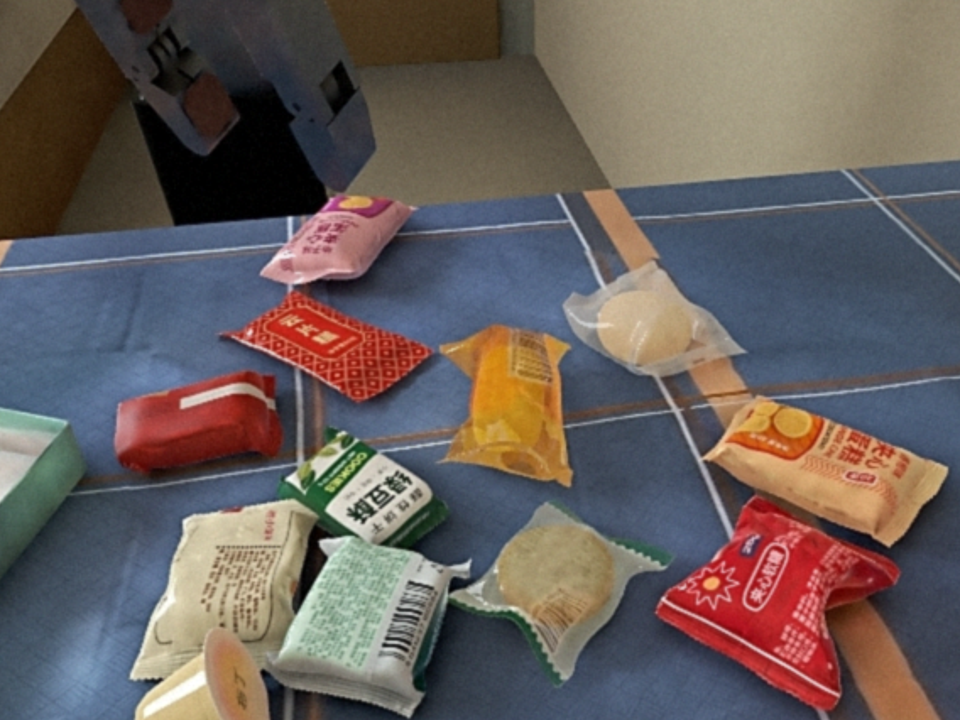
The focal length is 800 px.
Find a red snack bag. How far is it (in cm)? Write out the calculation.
Location: (771, 617)
Endpoints: (742, 663), (811, 525)
Span in the image = √((811 − 742)² + (663 − 525)²) = 154 px
Real span ≈ 6.3 cm
Depth = focal length × real span ÷ span in the image = 800 × 6.3 ÷ 154 = 32.7 cm
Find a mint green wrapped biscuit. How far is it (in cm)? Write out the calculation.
Location: (370, 632)
Endpoints: (337, 694), (392, 547)
Span in the image = √((392 − 337)² + (694 − 547)²) = 157 px
Real span ≈ 6.2 cm
Depth = focal length × real span ÷ span in the image = 800 × 6.2 ÷ 157 = 31.6 cm
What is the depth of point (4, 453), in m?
0.407
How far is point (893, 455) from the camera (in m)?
0.384
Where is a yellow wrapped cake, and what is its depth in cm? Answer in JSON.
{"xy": [518, 441], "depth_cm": 39.5}
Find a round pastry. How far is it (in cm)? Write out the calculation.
Location: (567, 575)
Endpoints: (513, 535), (608, 619)
Span in the image = √((608 − 513)² + (619 − 535)²) = 127 px
Real span ≈ 5.5 cm
Depth = focal length × real span ÷ span in the image = 800 × 5.5 ÷ 127 = 34.6 cm
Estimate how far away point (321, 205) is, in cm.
75.6
